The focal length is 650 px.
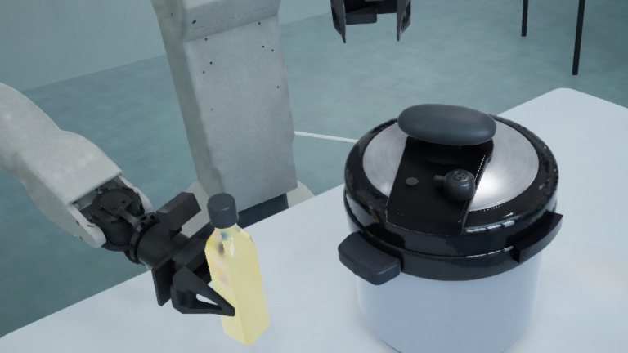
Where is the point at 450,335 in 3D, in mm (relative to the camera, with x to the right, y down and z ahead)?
(163, 190, 779)

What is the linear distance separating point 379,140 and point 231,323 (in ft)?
0.938

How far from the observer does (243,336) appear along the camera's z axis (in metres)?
0.775

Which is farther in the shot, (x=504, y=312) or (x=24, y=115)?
(x=24, y=115)

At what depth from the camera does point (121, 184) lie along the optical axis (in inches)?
34.92

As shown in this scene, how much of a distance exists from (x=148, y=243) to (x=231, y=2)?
451 millimetres

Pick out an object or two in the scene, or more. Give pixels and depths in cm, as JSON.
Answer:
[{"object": "yellow bottle", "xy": [231, 247], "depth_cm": 70.0}]

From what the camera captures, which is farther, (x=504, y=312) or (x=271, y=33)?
(x=271, y=33)

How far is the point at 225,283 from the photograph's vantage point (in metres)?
0.730

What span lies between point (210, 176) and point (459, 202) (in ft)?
2.498

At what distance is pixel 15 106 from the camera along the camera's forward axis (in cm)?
92.3

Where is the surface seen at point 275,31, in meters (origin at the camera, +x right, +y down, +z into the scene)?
(-0.070, -0.262, 1.178)

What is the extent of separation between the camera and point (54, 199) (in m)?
0.845

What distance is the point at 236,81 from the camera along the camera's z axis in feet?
3.903

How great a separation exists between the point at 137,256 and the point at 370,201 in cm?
30.9

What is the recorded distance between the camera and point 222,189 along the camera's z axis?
130.0 cm

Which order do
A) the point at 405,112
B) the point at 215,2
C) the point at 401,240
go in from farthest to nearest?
the point at 215,2 → the point at 405,112 → the point at 401,240

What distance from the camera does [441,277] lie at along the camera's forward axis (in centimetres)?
71.5
